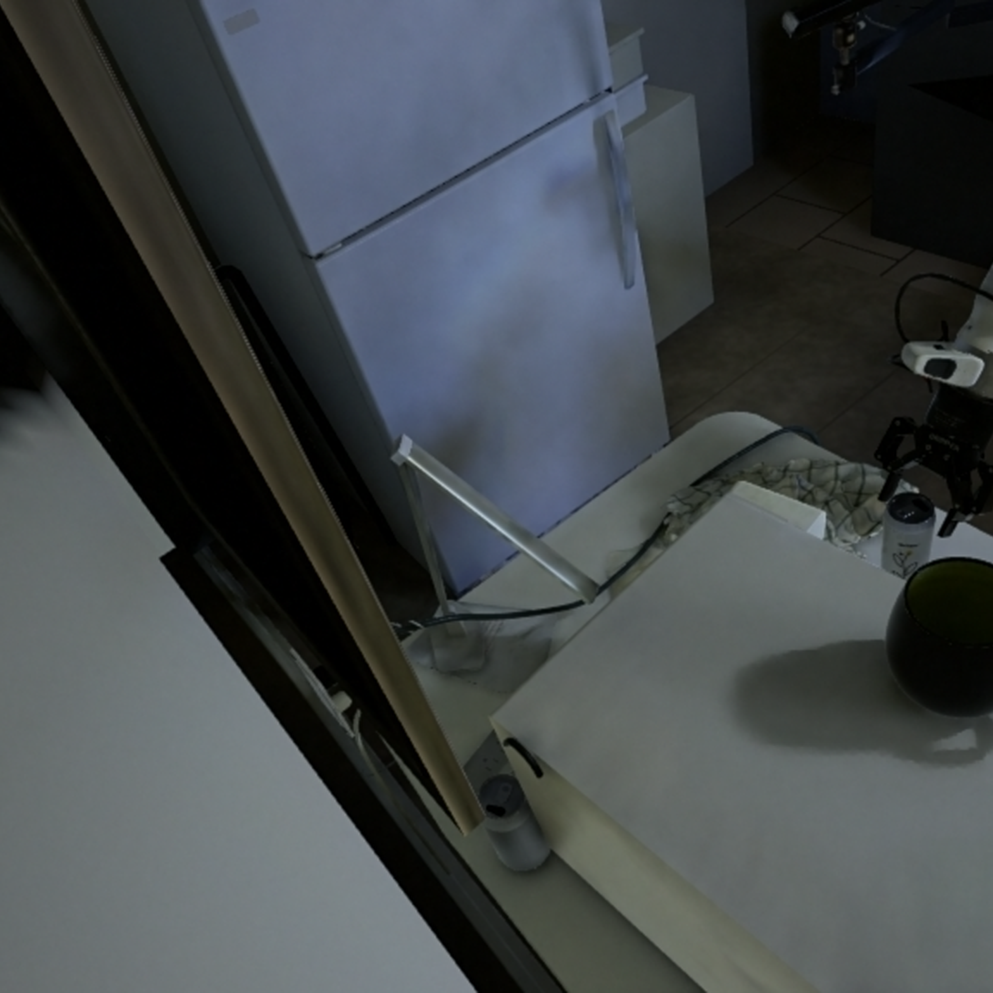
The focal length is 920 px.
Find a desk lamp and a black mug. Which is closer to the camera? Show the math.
Desk lamp: pixel (440, 474), depth ≈ 106.7 cm
Black mug: pixel (936, 626), depth ≈ 78.2 cm
Depths: 78.2 < 106.7
Closer to the camera: black mug
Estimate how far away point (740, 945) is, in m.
0.707
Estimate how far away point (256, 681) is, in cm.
235.2
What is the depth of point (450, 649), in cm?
129.9
